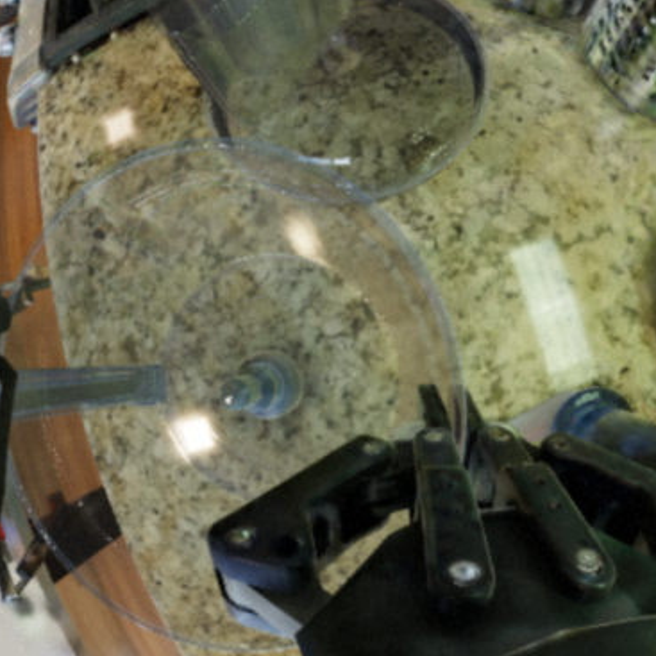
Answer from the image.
How much more forward travel do the fingers need to be level with the stove grate located at (104, 16)? Answer in a sentence.
The forward offset of the stove grate located at (104, 16) from the gripper's fingertips along the approach axis is 20.7 centimetres.
how far forward must the claw go to be level with the clear plastic kitchenware located at (386, 100)
Answer in a sentence.
The forward offset of the clear plastic kitchenware located at (386, 100) from the gripper's fingertips along the approach axis is 12.3 centimetres.
Figure out whether the silver utensil holder located at (635, 90) lies left or right of the hand. Answer in a sentence.
Relative to my fingers, the silver utensil holder located at (635, 90) is on my right.
Along the gripper's forward direction, how far do the fingertips have left to the silver utensil holder located at (635, 90)? Answer in a sentence.
For the fingertips to be even with the silver utensil holder located at (635, 90), the arm must advance 13.1 centimetres.
left or right to line up w/ the stove grate located at (104, 16)? Answer in a sentence.
Compared with the jaws, the stove grate located at (104, 16) is off to the left.
